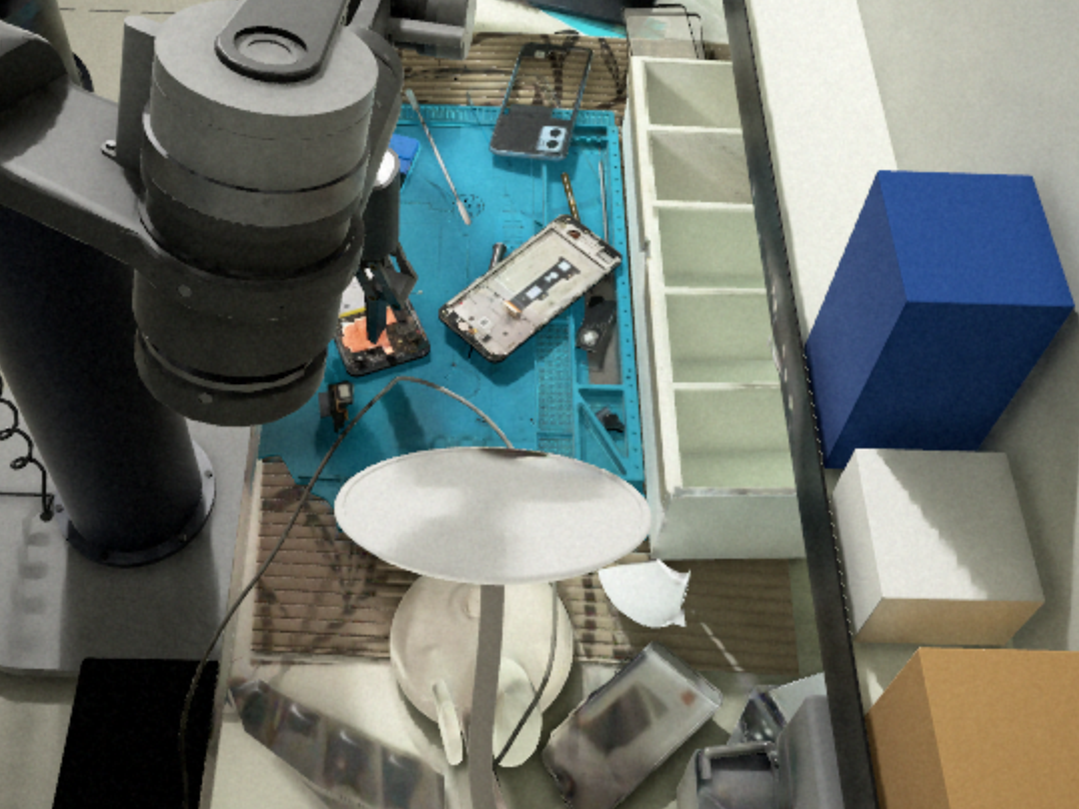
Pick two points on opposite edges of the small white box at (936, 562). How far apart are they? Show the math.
True size ≈ 10.6 cm
Edges: (936, 451), (936, 644)
Apparent size = 644 - 451 = 193 px
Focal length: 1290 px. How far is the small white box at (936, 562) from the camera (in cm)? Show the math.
Depth = focal length · true size / apparent size = 1290 · 10.6 / 193 = 70.8 cm
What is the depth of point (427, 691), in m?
0.883
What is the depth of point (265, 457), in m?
1.011
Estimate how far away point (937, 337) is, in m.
0.674
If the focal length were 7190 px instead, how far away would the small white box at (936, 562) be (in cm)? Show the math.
Depth = focal length · true size / apparent size = 7190 · 10.6 / 193 = 394.9 cm
